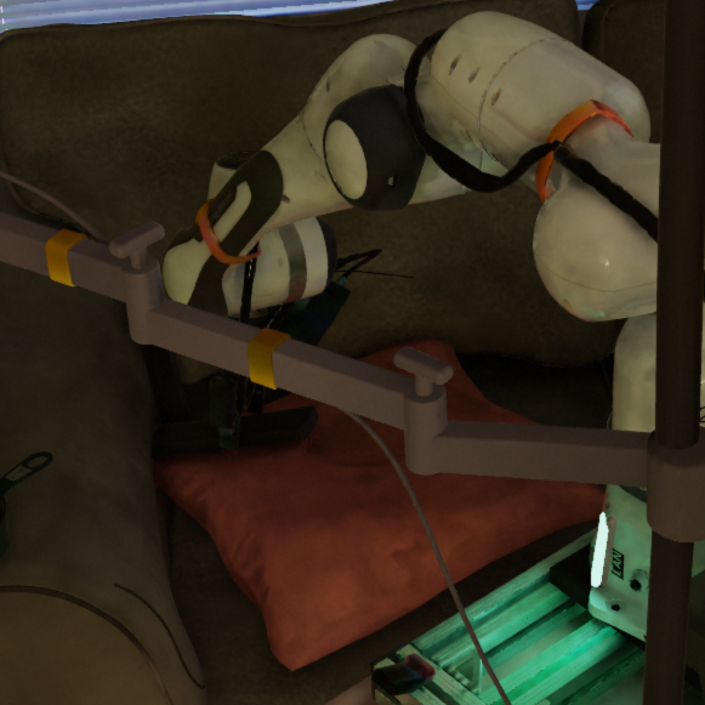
Camera-wise, the point at <362, 295> or the point at <142, 329>, which is closer?
Answer: point at <142, 329>
depth of the dark rectangular bar located at <265, 435>
I need it in m.
Answer: 2.18
Determine whether the point at <129, 155> is located at a distance greater than 4 m from the camera.
Answer: no
How far into the scene is the point at <52, 124>, counting from the camera? I need it in m.
Answer: 2.33
